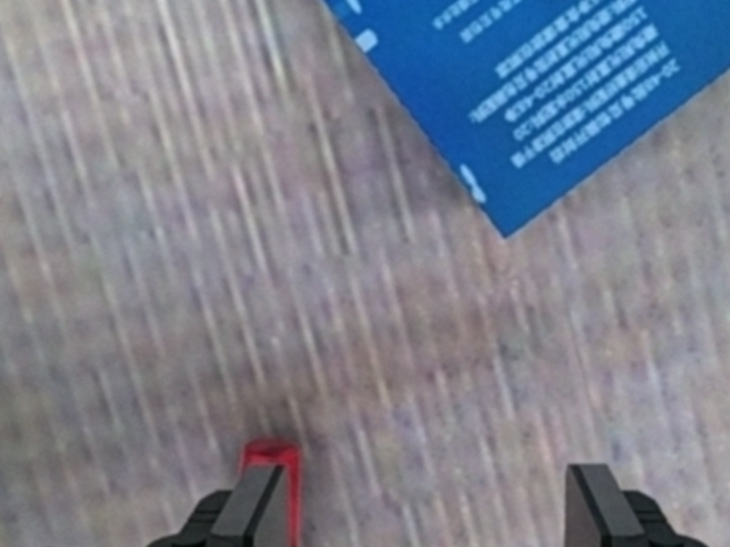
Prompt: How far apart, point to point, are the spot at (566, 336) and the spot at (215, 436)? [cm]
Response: 10.0

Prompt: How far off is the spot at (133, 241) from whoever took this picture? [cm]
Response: 30.5

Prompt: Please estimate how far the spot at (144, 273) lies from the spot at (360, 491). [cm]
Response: 8.4

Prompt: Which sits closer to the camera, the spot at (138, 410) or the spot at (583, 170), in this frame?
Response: spot at (583, 170)

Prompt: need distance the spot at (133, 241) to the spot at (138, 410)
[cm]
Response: 4.7

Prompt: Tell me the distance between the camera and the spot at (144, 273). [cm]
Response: 30.7

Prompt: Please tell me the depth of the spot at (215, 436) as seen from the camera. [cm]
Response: 31.4

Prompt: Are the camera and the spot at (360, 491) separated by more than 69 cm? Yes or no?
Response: No

